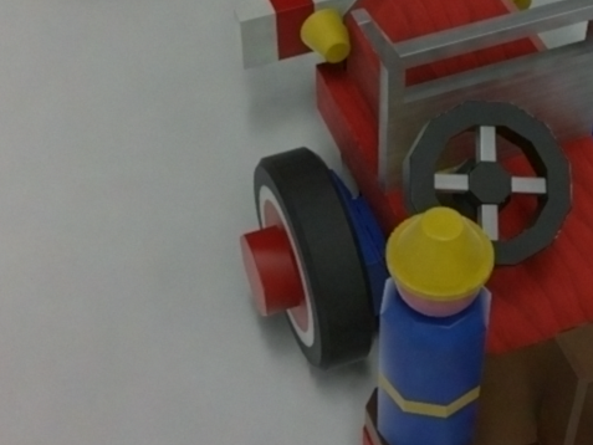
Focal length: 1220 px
**Question:** what is distance of the toy truck wheel at (328, 235) to the camera
**Answer:** 24.4cm or so.

**Question:** Is the camera more than 30cm away from the firefighter at (410, 392)?
**Answer:** no

**Question:** What's the camera's distance to pixel (246, 359)?
**Answer:** The depth is 28.1cm.

**Question:** Estimate the distance between the camera and the steering wheel at (465, 185).
**Answer:** Roughly 21.9cm.

**Question:** Checking: how far is pixel (221, 194) from my camera right now?
**Answer:** I'd say 31.4cm.

**Question:** What's the z-distance of pixel (275, 286) from the camera?
**Answer:** Roughly 25.7cm from the viewpoint.

